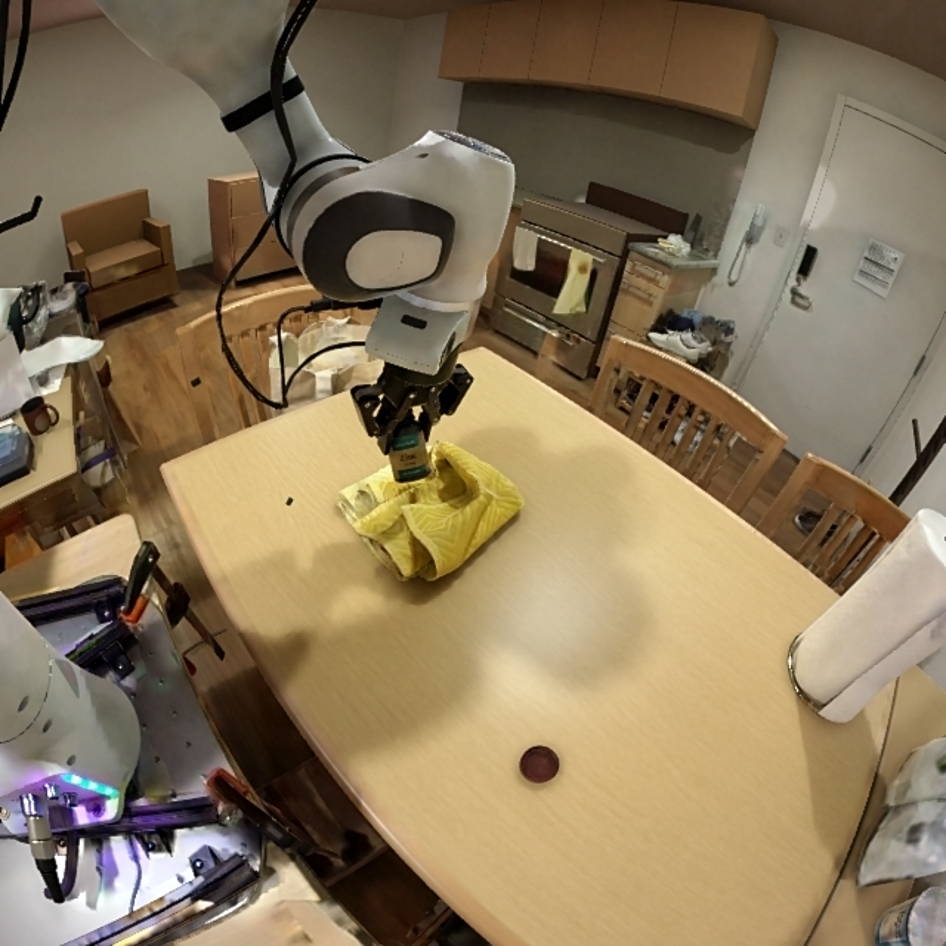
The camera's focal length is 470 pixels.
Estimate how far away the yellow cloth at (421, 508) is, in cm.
65.5
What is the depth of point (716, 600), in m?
0.61
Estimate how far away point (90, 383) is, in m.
1.31
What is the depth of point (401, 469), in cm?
53.9
